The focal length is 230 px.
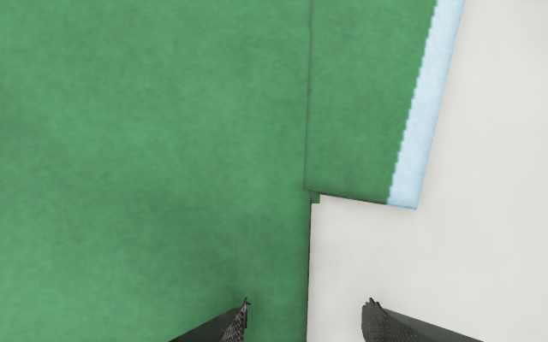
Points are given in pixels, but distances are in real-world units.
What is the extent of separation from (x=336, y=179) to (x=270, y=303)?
58mm

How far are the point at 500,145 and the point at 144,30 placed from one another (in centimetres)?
17.0

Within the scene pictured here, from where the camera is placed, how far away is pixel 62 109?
3.53 inches

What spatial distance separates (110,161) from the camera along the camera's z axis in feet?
0.298

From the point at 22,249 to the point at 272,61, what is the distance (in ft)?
0.398

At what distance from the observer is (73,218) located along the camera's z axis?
3.51 inches

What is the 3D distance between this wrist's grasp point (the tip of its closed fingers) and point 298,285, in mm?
13

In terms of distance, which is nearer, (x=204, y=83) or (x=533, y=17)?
(x=204, y=83)

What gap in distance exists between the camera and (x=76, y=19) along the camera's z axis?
91 millimetres

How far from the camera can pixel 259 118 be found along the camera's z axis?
3.83 inches

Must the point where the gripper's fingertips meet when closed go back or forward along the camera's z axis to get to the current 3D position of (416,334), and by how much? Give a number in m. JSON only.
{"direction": "back", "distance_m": 0.030}

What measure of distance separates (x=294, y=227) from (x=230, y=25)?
0.089 meters

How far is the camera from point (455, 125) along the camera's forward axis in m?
0.112

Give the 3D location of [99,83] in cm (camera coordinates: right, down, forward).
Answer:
(-6.8, -3.4, 9.1)

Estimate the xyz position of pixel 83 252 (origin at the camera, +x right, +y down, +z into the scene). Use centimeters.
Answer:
(-7.3, 3.1, 8.9)

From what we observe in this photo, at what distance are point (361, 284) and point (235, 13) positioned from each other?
130 millimetres

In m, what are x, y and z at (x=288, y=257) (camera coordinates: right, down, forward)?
(0.006, 0.036, 0.097)

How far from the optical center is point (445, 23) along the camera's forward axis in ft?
0.351

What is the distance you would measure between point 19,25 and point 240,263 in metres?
0.126

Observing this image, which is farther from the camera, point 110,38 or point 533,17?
point 533,17

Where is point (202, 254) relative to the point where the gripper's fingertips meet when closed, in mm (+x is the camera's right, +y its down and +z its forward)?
(-40, -19, 8)

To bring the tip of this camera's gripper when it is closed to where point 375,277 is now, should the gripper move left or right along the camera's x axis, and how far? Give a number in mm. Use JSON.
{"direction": "right", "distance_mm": 35}

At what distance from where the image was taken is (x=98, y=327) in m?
0.089

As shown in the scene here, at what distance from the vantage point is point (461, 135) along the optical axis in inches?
4.40

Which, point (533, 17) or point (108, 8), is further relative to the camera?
point (533, 17)
